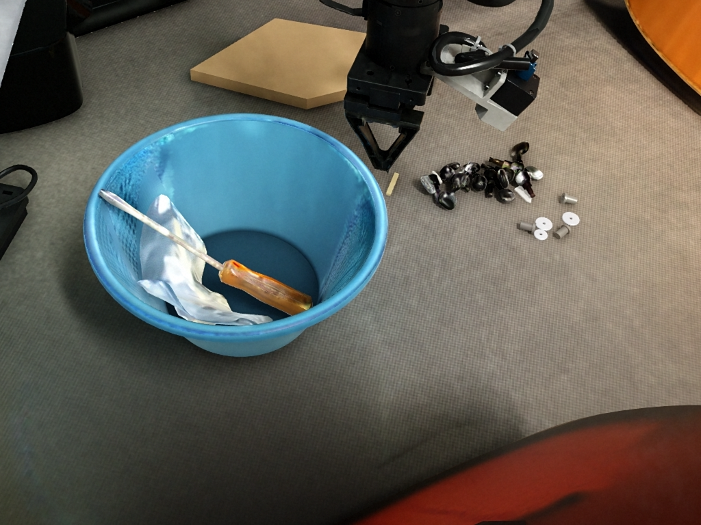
The distance between the camera and the surface at [231, 353] comes out to 65.3 cm.
Comparing the glossy black rounded knob at [443, 198] and the orange screwdriver at [235, 279], the smaller distance from the camera belongs to the orange screwdriver.
Straight-line distance, the glossy black rounded knob at [443, 198] to the surface at [349, 169]: 16.5 cm.
